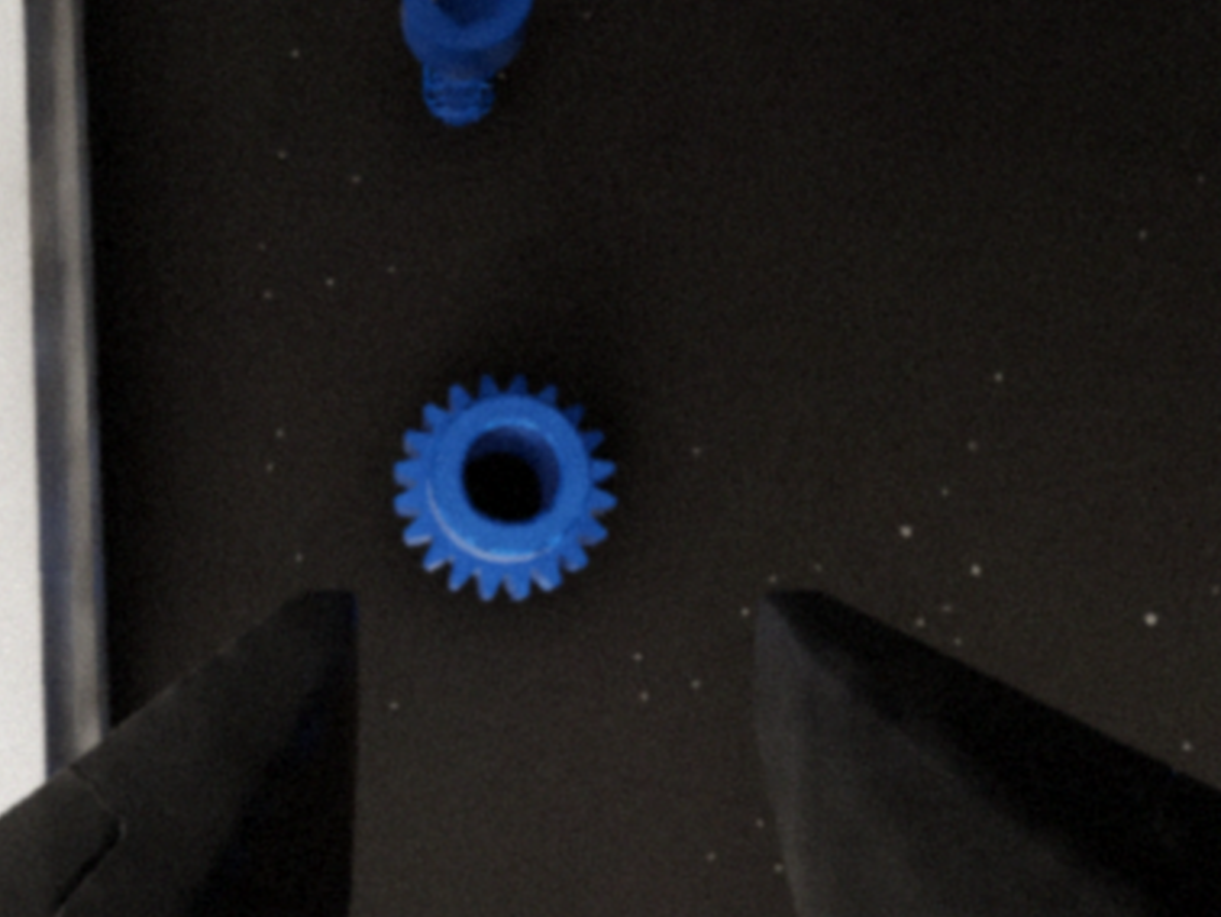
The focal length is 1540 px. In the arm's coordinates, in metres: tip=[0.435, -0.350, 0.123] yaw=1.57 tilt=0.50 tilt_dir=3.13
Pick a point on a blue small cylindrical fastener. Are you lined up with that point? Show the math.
Blue small cylindrical fastener: at (466, 33)
Where the gripper would land: (509, 657)
Gap right in the image: about -0.005 m
Gap up in the image: about 0.059 m
Image right, in the arm's axes = (cos(yaw), sin(yaw)) = (cos(1.57), sin(1.57)) = (0.001, 1.000)
Image up, in the arm's axes = (-sin(yaw), cos(yaw)) = (-1.000, 0.001)
Move = gap right * image right + gap up * image up = -0.005 * (0.001, 1.000) + 0.059 * (-1.000, 0.001) = (-0.059, -0.005) m
Target = tip + move = (0.435, -0.350) + (-0.059, -0.005) = (0.376, -0.355) m
Distance to move = sqrt((-0.059)^2 + (-0.005)^2) = 0.059 m
Lined up (within 0.02 m)? 0.059 >= 0.02, so no
